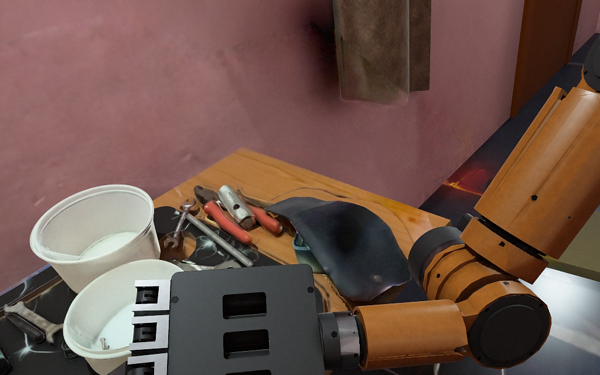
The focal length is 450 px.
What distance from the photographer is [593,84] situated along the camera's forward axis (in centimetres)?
40.6

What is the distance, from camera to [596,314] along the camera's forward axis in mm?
1352

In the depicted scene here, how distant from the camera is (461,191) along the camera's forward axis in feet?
6.405

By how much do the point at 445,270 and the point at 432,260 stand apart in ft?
0.100

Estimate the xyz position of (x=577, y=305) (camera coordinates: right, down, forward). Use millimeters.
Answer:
(850, 362, 1388)

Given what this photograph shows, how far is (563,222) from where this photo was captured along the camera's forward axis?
15.07 inches

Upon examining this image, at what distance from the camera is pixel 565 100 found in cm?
38.6

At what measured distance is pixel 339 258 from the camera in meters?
0.552

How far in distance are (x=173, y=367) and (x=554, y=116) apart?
373 mm

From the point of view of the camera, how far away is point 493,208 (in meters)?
0.407

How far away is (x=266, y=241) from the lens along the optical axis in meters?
0.685

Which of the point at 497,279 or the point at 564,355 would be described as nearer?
the point at 497,279

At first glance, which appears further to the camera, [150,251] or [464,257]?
[150,251]

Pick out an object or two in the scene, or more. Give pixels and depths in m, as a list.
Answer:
- dark curved sheet (336, 234): 0.586 m
- black punch (31, 330): 0.566 m
- long metal rod (242, 256): 0.626 m
- silver open-end wrench (21, 307): 0.611 m
- red-handled pliers (209, 202): 0.750 m
- grey box spanner (238, 207): 0.714 m

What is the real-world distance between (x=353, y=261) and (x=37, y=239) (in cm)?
41.2

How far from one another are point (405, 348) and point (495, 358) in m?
0.094

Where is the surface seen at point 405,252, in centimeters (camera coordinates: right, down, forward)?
(14.5, 9.0, 62.3)
